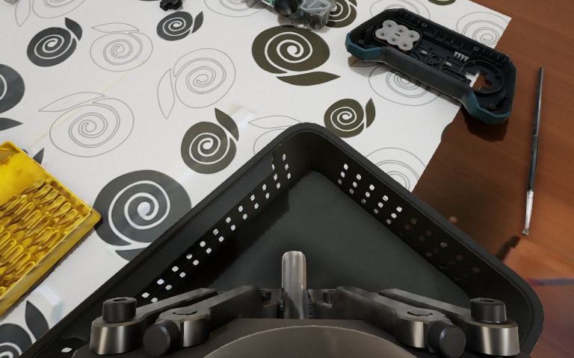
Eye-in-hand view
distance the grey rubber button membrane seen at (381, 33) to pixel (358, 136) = 11.7cm
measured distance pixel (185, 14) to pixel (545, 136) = 37.1cm
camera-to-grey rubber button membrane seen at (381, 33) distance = 34.2cm
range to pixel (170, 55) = 34.3cm
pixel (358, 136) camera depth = 30.4cm
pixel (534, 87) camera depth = 32.8cm
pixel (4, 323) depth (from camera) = 23.8cm
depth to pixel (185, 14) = 36.8cm
